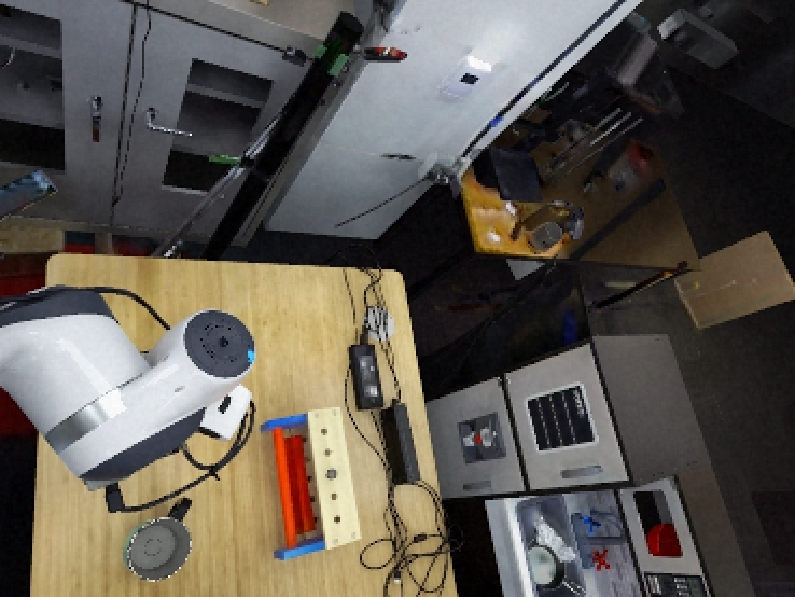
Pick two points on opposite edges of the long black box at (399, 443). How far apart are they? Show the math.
True size ≈ 17.4 cm
Edges: (392, 405), (408, 484)
Size in pixels = √((408 − 392)² + (484 − 405)²) = 81 px
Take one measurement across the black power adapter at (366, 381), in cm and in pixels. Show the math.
True size ≈ 15.1 cm
Edges: (361, 345), (370, 409)
Size in pixels = √((370 − 361)² + (409 − 345)²) = 65 px
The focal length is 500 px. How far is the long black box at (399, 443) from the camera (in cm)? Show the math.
Distance from the camera = focal length × true size ÷ size in pixels = 500 × 17.4 ÷ 81 = 107.4 cm
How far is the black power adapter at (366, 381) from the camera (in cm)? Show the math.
Distance from the camera = focal length × true size ÷ size in pixels = 500 × 15.1 ÷ 65 = 116.2 cm
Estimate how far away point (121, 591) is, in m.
0.824
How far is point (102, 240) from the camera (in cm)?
170.7
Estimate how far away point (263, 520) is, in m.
0.976
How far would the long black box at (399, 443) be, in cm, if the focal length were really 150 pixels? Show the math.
Distance from the camera = focal length × true size ÷ size in pixels = 150 × 17.4 ÷ 81 = 32.2 cm
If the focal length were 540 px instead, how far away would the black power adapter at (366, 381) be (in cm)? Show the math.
Distance from the camera = focal length × true size ÷ size in pixels = 540 × 15.1 ÷ 65 = 125.4 cm
